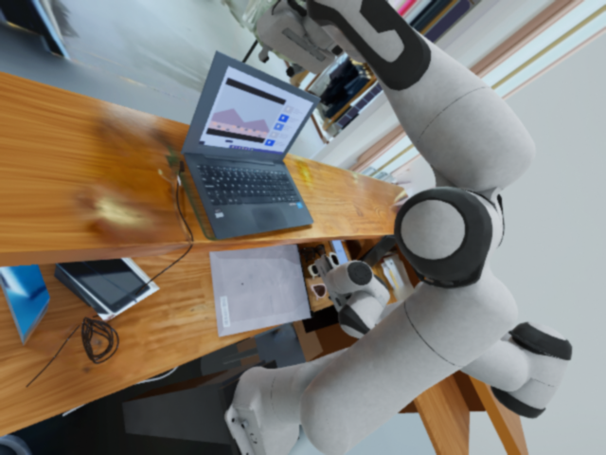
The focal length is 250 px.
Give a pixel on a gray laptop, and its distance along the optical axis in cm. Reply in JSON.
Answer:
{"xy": [261, 194], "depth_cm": 69.0}

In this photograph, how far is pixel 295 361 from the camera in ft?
4.248

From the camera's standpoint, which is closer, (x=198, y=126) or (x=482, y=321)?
(x=482, y=321)

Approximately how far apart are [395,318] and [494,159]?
0.806 ft

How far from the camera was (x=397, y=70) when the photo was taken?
1.058 ft

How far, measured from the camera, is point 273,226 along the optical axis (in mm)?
661

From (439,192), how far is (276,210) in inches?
18.77

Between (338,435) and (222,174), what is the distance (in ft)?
1.843

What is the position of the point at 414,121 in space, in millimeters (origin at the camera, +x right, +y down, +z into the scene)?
(154, -146, 347)

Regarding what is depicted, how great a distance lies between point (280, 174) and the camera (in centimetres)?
79.7

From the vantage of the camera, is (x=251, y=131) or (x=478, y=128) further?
(x=251, y=131)

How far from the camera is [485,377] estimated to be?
54.9cm

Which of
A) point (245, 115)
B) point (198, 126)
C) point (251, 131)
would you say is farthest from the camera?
point (251, 131)

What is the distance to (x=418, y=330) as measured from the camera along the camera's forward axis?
0.336 m

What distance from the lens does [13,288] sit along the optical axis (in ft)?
1.354

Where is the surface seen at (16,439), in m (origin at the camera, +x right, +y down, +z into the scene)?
(-0.983, 0.727, 0.861)

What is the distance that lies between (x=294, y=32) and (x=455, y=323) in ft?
1.935

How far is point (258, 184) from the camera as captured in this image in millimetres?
702
